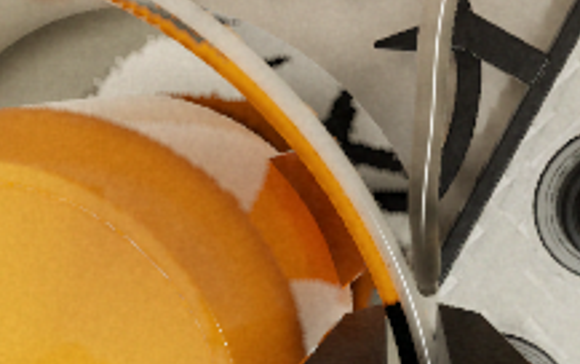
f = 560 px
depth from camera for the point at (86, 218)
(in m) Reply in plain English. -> Depth: 0.090 m.
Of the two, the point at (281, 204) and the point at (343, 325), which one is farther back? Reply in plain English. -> That would be the point at (281, 204).
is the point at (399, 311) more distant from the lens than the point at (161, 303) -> Nope
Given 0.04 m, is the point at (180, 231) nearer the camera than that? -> Nope
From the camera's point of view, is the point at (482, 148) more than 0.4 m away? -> Nope
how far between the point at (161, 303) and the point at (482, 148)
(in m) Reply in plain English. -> I get 0.118 m.
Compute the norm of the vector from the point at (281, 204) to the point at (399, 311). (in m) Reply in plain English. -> Approximately 0.043 m.
